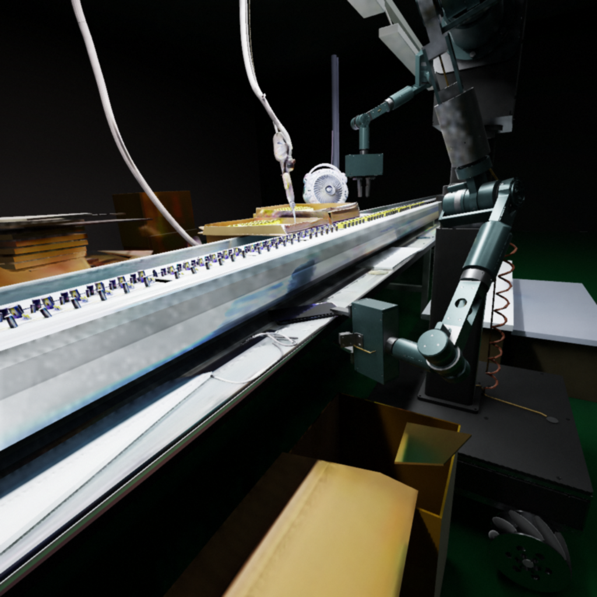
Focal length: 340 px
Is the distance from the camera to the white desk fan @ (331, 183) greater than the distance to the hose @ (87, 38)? yes
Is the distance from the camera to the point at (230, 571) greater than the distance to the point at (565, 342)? no
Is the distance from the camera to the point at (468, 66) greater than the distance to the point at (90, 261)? no
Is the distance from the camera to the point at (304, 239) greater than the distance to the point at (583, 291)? no
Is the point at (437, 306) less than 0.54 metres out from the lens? no
